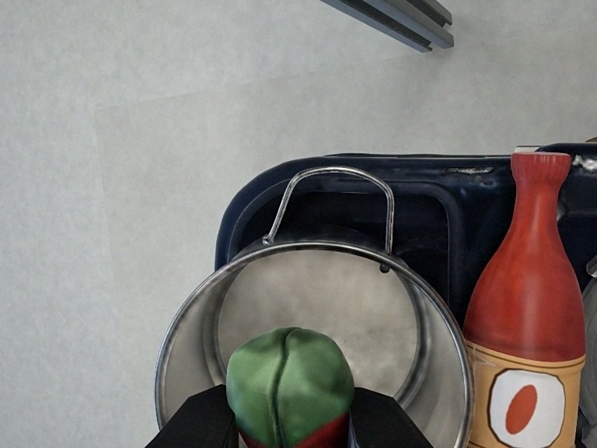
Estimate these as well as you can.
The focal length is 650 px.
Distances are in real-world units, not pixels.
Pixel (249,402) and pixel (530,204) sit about 10 centimeters from each other.
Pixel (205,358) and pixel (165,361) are 6 centimeters apart.
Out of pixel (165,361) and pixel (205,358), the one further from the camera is pixel (205,358).
